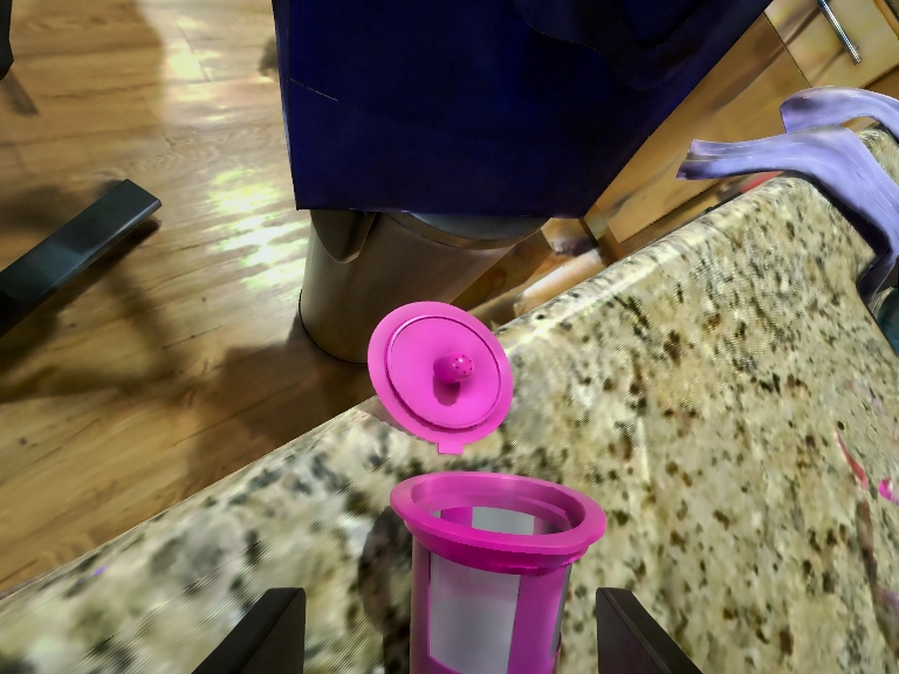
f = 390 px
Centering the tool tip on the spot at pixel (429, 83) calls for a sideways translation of 13 millimeters left.
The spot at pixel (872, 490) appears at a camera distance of 211 millimeters.
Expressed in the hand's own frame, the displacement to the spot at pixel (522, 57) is 45 millimeters right, 257 millimeters up and 116 millimeters forward.
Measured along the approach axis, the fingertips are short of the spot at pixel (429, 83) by 126 millimeters.
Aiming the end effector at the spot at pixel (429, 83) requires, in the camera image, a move up.
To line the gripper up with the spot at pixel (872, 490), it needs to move 228 millimeters right.
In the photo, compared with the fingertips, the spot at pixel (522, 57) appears higher.
